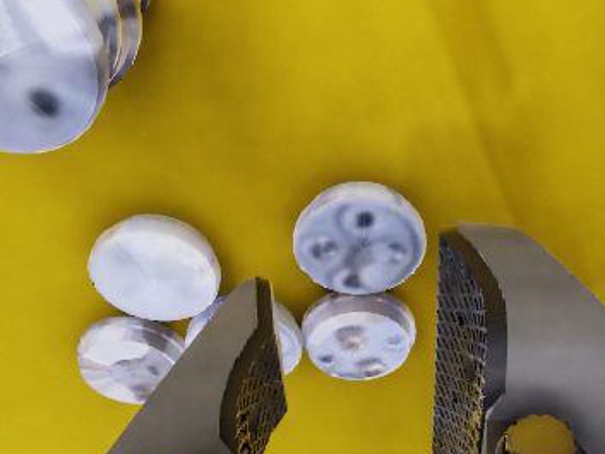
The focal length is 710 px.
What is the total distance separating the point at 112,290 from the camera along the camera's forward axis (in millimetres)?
148

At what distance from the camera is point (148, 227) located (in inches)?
5.43

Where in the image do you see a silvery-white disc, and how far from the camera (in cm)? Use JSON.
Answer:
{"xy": [371, 223], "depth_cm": 13.4}

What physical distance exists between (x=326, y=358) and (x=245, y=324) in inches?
2.03

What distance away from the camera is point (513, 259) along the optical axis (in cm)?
9.1

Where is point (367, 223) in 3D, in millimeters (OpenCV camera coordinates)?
(12, -1, 134)

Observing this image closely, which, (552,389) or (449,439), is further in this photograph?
(449,439)

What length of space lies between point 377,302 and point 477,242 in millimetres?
60

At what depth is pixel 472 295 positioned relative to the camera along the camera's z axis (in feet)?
0.301

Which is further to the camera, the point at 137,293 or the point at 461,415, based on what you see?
the point at 137,293

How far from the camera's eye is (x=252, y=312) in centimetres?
11.4

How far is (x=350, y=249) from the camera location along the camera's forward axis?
0.138m

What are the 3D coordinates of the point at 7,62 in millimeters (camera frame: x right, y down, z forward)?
(-34, -19, 87)

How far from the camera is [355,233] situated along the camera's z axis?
0.135 meters

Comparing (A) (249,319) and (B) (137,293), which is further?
(B) (137,293)

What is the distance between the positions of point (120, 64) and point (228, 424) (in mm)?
52

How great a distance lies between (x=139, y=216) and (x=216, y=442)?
6.0 centimetres

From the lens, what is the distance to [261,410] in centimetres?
11.3
